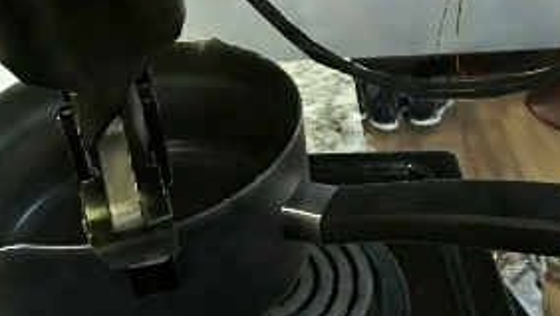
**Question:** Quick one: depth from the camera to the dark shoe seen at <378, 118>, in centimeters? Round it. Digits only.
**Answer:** 224

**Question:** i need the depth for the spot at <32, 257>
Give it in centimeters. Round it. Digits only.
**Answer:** 29

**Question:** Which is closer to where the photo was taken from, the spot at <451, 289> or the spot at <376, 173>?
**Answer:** spot at <451, 289>

